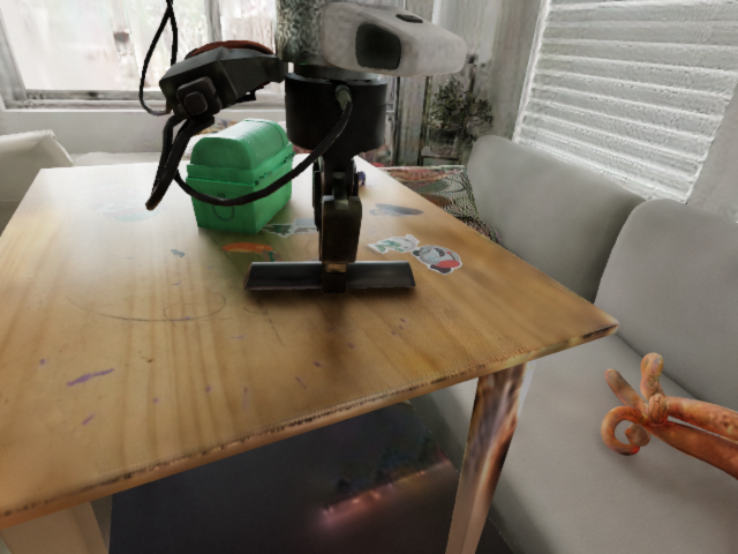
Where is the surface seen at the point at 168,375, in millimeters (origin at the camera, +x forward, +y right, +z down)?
(290, -134, 66)

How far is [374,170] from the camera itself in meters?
0.736

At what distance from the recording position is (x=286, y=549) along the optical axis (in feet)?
2.290

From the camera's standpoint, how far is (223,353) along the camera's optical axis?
312 millimetres

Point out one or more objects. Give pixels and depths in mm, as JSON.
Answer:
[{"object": "black remote", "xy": [310, 276], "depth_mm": 383}]

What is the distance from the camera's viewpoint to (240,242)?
468mm

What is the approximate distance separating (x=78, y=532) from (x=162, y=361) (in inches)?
4.56

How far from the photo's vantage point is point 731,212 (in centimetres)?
115.2

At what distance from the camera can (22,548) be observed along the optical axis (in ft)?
0.869

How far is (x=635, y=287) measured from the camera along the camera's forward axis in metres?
1.173

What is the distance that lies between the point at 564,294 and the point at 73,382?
401mm

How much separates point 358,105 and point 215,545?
0.721 metres

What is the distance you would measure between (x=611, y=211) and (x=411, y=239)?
103.0cm

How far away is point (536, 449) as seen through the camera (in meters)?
0.886

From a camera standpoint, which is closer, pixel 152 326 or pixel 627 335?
pixel 152 326

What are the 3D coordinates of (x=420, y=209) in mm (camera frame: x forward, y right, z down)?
(587, 69, -91)

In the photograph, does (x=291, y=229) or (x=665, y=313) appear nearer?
(x=291, y=229)

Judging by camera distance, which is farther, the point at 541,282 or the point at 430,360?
the point at 541,282
